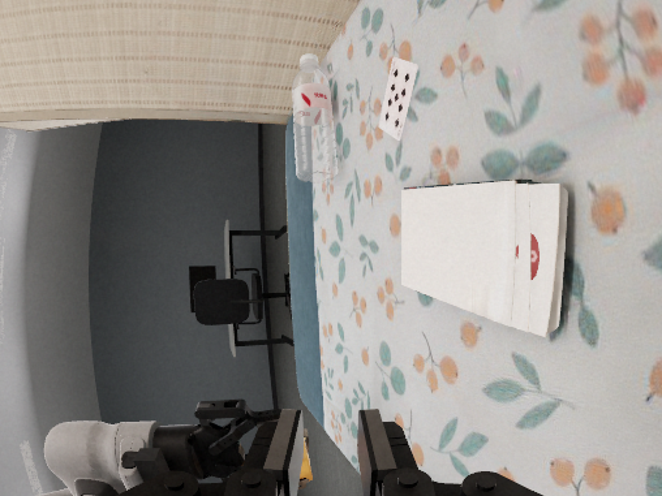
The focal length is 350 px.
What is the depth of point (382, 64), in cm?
40.1
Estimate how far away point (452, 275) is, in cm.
25.5
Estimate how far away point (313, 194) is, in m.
0.657
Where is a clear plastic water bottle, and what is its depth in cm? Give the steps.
Position in the image: (318, 138)
Opposite edges: (293, 122), (332, 119)
Apparent size = √((332 - 293)² + (122 - 119)²) = 39 px
Real size ≈ 6.1 cm
Depth = focal length · real size / apparent size = 350 · 6.1 / 39 = 54.7 cm
